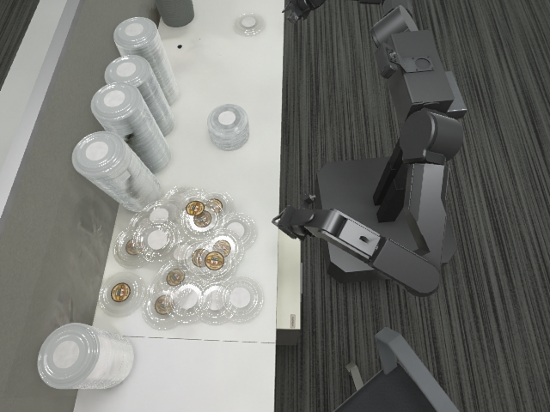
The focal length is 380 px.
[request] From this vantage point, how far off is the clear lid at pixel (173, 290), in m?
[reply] 1.20 m
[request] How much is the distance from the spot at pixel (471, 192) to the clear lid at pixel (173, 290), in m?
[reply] 1.78 m
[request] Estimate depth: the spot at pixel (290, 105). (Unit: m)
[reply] 2.50 m
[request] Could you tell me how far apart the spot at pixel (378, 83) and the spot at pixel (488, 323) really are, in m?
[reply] 1.60 m
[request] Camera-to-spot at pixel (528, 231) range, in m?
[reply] 2.07 m
